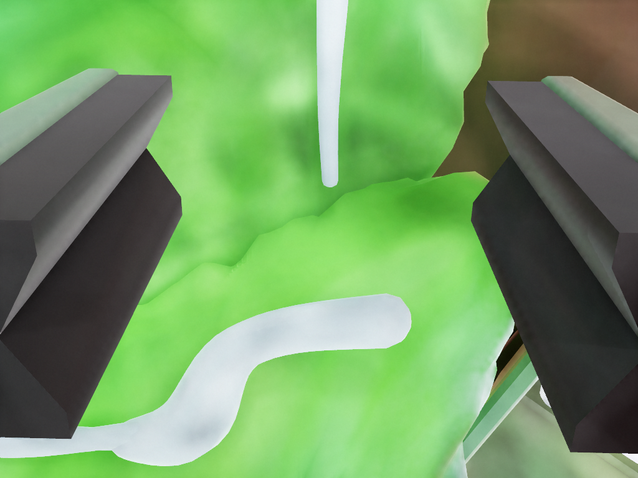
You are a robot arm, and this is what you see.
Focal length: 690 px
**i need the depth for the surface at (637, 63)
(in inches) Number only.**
12.2

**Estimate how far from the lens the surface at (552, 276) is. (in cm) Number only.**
7.4

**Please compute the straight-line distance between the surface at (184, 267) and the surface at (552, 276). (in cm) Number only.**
14.1

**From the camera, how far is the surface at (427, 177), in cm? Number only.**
24.5

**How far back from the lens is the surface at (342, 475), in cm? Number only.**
19.9

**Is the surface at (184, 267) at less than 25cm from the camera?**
Yes.

